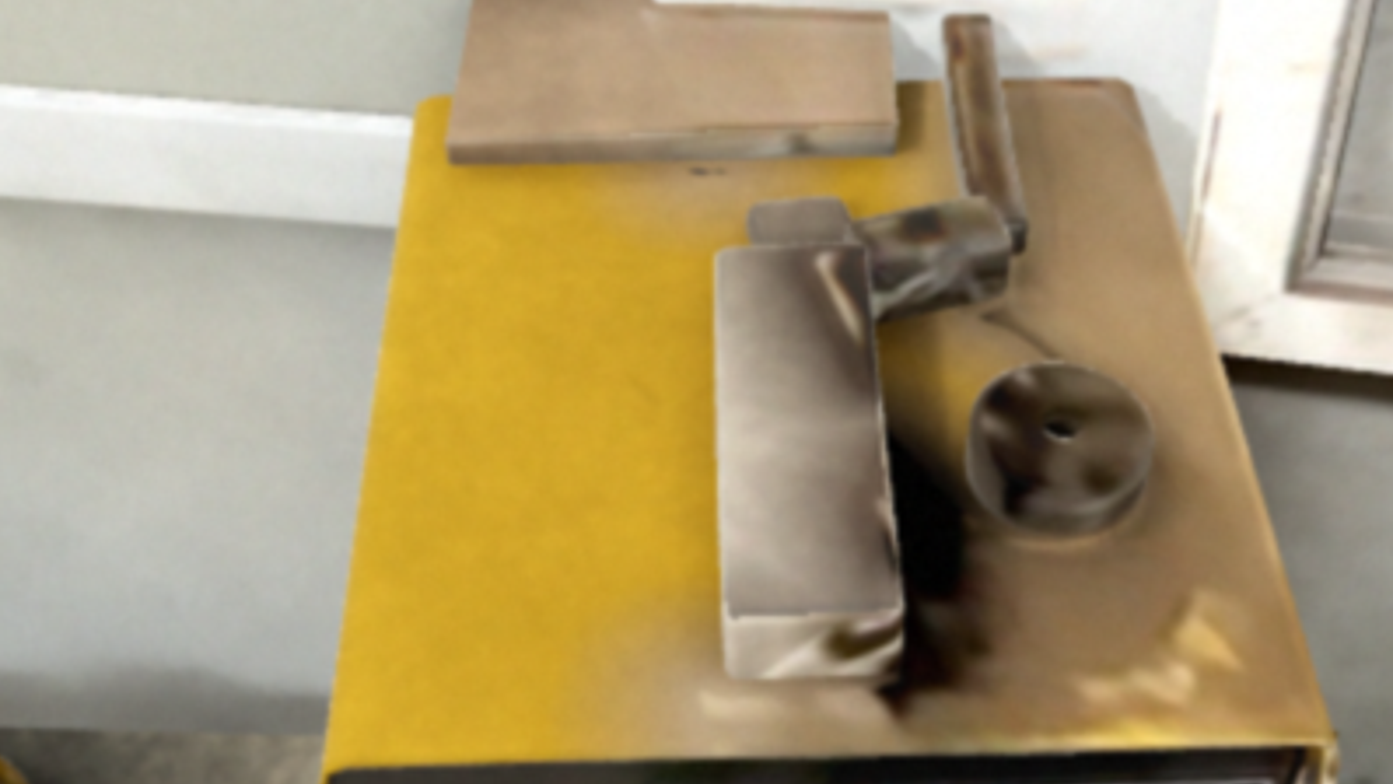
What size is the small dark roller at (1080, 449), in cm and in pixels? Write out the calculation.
Physical size: about 3.8 cm
Edges: (966, 449), (1150, 449)
Size in pixels = 1150 - 966 = 184 px
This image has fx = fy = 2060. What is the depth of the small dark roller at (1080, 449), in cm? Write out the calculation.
Distance from the camera = focal length * physical size / size in pixels = 2060 * 3.8 / 184 = 42.5 cm
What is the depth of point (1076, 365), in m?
0.446
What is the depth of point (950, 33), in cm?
53.8
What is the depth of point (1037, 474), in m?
0.423
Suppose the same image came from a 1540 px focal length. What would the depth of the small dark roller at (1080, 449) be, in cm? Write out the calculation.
Distance from the camera = focal length * physical size / size in pixels = 1540 * 3.8 / 184 = 31.8 cm
